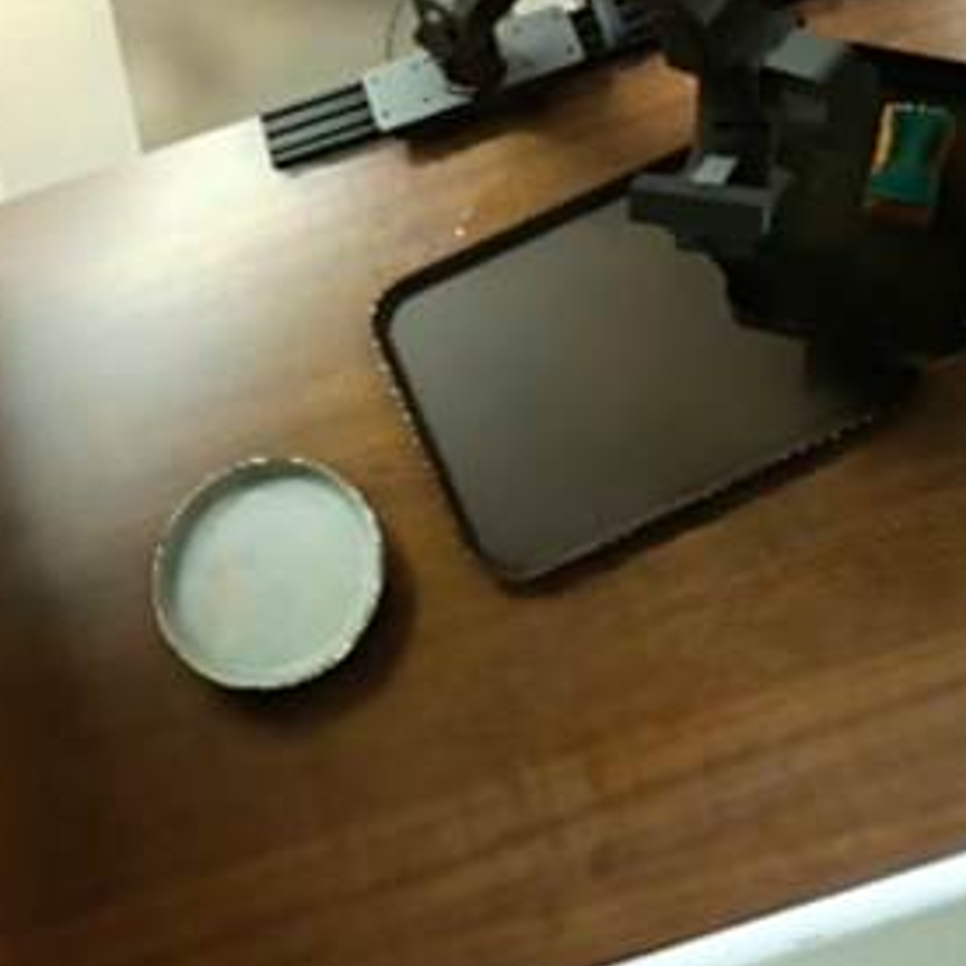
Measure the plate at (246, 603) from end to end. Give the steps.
Physical size ≈ 18.4 cm
Edges: (266, 458), (266, 686)
Size in the image = 686 - 458 = 228 px
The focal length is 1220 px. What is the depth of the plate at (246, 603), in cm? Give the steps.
Distance from the camera = focal length · physical size / size in the image = 1220 · 18.4 / 228 = 98.5 cm
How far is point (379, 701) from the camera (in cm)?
96.4
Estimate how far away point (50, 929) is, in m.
0.93
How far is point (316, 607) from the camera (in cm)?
98.2
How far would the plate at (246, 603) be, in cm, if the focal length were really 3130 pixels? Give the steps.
Distance from the camera = focal length · physical size / size in the image = 3130 · 18.4 / 228 = 252.6 cm
